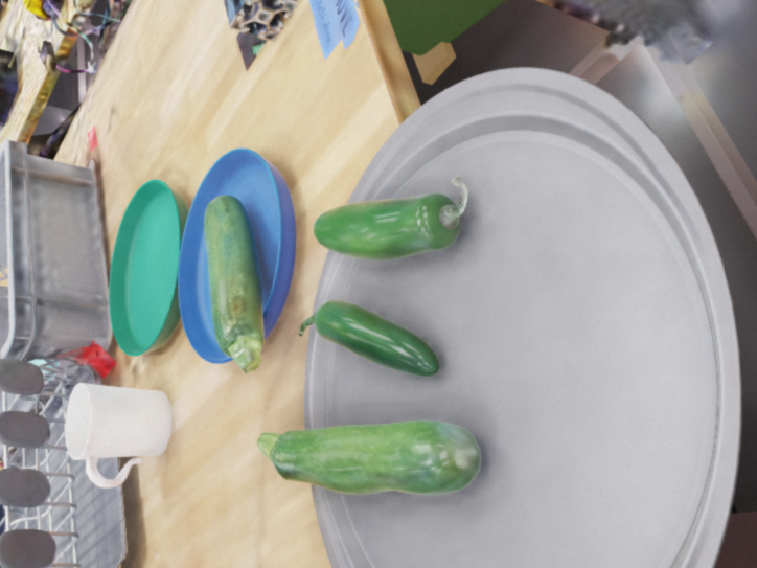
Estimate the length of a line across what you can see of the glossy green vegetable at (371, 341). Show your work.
Physical size ≈ 2.9 cm
Edge pixels: (365, 358), (381, 315)
Apparent size = √((381 − 365)² + (358 − 315)²) = 46 px
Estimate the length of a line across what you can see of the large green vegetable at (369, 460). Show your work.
Physical size ≈ 4.1 cm
Edge pixels: (369, 424), (369, 493)
Apparent size = 493 − 424 = 69 px
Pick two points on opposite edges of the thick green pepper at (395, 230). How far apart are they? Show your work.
Physical size ≈ 3.8 cm
Edge pixels: (387, 198), (402, 258)
Apparent size = √((402 − 387)² + (258 − 198)²) = 62 px
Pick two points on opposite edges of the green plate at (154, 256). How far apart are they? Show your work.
Physical size ≈ 18.5 cm
Edge pixels: (140, 354), (154, 180)
Apparent size = √((154 − 140)² + (354 − 180)²) = 175 px
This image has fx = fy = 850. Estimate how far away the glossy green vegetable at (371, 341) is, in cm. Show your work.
Distance from the camera = focal length × physical size ÷ apparent size = 850 × 2.9 ÷ 46 = 53.6 cm
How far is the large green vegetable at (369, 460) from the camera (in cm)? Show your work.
Distance from the camera = focal length × physical size ÷ apparent size = 850 × 4.1 ÷ 69 = 50.5 cm
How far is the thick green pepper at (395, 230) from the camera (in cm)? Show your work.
Distance from the camera = focal length × physical size ÷ apparent size = 850 × 3.8 ÷ 62 = 52.1 cm
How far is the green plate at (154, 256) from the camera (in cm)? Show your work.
Distance from the camera = focal length × physical size ÷ apparent size = 850 × 18.5 ÷ 175 = 89.9 cm
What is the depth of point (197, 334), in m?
0.767
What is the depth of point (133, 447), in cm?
80.5
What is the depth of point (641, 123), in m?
0.398
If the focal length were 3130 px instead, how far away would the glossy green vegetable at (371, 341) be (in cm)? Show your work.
Distance from the camera = focal length × physical size ÷ apparent size = 3130 × 2.9 ÷ 46 = 197.3 cm
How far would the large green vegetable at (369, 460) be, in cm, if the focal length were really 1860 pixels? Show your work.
Distance from the camera = focal length × physical size ÷ apparent size = 1860 × 4.1 ÷ 69 = 110.5 cm
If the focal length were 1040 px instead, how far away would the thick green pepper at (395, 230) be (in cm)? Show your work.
Distance from the camera = focal length × physical size ÷ apparent size = 1040 × 3.8 ÷ 62 = 63.7 cm
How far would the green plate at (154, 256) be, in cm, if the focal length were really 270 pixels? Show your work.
Distance from the camera = focal length × physical size ÷ apparent size = 270 × 18.5 ÷ 175 = 28.5 cm
